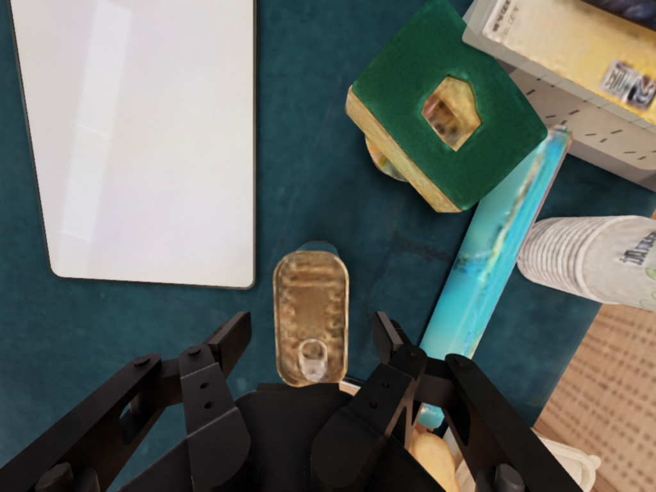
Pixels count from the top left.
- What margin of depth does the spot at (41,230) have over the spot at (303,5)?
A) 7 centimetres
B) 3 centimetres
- B)
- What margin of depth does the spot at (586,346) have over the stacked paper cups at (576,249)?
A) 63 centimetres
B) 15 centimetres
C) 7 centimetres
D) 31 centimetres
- D)
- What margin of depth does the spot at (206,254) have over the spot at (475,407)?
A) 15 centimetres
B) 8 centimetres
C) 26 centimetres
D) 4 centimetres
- A)
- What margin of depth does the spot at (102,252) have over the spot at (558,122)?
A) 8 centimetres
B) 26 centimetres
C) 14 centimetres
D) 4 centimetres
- D)
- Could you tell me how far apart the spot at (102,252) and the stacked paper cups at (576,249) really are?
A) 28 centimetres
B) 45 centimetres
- B)
